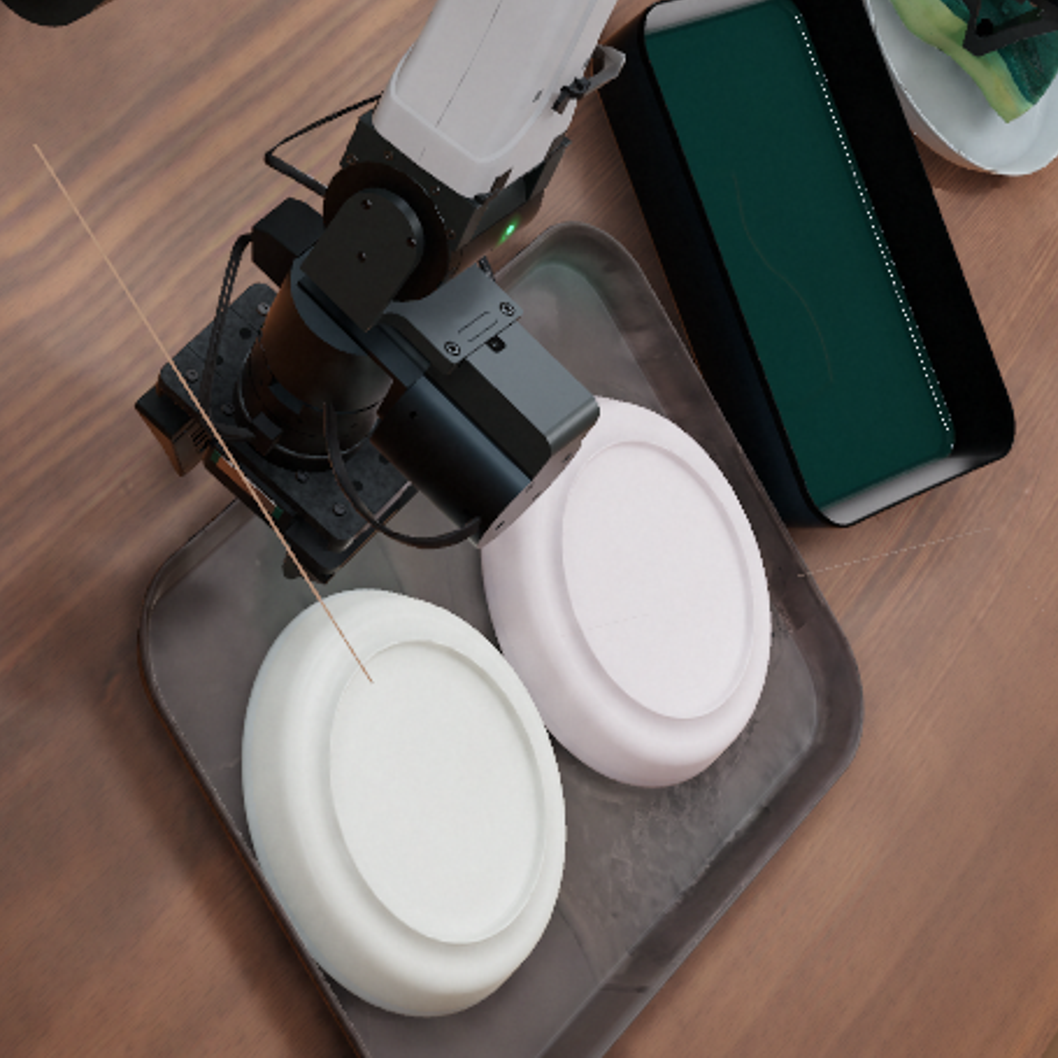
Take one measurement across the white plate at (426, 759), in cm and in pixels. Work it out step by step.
True size: about 17.9 cm
Edges: (308, 606), (497, 985)
Size in pixels = sqrt((497 - 308)^2 + (985 - 606)^2) = 424 px
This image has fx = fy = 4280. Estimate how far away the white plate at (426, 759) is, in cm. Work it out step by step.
Distance from the camera = focal length * true size / size in pixels = 4280 * 17.9 / 424 = 180.7 cm
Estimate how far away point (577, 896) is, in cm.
189.8
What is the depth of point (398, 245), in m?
1.570
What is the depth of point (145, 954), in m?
1.717
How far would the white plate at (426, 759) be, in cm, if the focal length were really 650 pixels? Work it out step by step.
Distance from the camera = focal length * true size / size in pixels = 650 * 17.9 / 424 = 27.4 cm
